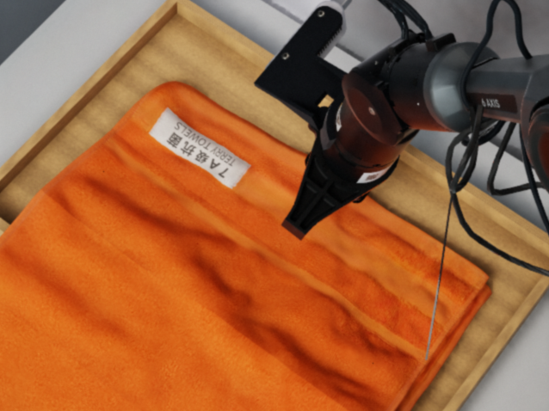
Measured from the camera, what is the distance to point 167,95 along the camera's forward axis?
4.080 ft

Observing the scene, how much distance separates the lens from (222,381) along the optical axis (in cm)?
111.3

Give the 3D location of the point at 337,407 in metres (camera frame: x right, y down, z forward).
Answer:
(0.047, 0.149, 1.099)

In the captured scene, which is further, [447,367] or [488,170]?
[488,170]

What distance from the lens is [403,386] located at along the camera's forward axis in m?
1.125

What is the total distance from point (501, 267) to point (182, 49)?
0.334m

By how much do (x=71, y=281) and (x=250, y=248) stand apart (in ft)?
0.476

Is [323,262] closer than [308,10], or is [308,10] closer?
[323,262]

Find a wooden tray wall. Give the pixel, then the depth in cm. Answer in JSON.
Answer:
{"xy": [490, 354], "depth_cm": 114.9}

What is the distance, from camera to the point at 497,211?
1210 mm

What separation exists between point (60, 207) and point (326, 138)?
8.96 inches

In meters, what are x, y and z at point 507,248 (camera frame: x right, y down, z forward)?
(0.190, 0.035, 1.213)

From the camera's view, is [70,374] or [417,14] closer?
[417,14]

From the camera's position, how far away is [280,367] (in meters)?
1.113

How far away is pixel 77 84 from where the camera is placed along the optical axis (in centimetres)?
127.6

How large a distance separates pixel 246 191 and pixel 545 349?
0.895 feet

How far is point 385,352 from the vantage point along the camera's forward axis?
114.3 centimetres

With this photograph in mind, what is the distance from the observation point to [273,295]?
1.161 metres
